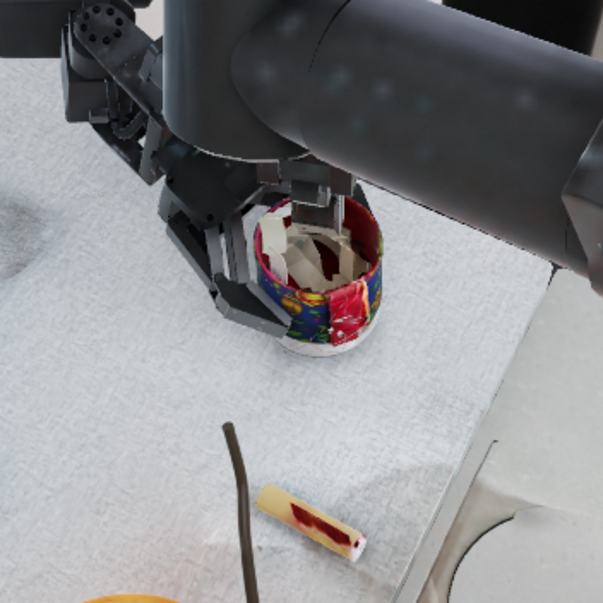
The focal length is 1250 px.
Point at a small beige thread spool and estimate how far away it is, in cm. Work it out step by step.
Position in the image: (355, 540)
Opposite edges: (260, 493), (362, 550)
Apparent span = √((362 - 260)² + (550 - 493)²) = 117 px
True span ≈ 7.3 cm
Depth = focal length × true span / apparent span = 1250 × 7.3 / 117 = 78.0 cm
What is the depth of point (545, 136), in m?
0.428
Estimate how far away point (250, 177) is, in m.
0.800
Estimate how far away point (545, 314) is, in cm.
89.2
